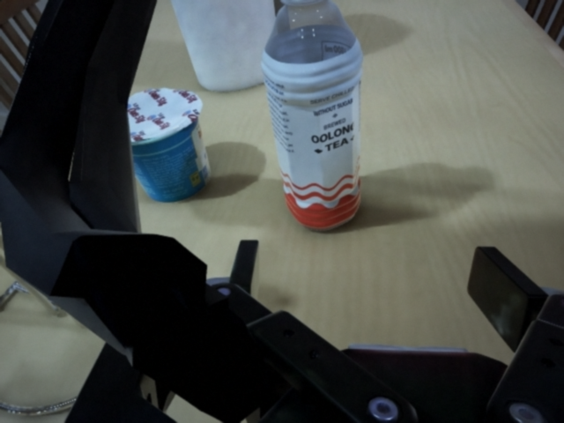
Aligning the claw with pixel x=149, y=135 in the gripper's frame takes 15.6 cm to the left and 1.9 cm up.
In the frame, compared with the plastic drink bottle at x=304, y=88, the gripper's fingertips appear lower.
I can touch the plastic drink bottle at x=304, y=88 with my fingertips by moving 2.3 cm to the left, 6.2 cm up and 10.2 cm forward.
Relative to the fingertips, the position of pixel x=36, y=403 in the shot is lower.
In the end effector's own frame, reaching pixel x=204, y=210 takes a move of 11.7 cm to the left, 5.9 cm down and 20.6 cm forward.
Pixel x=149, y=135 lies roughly 24.2 cm from the fingertips.
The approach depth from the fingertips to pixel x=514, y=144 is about 24.6 cm.
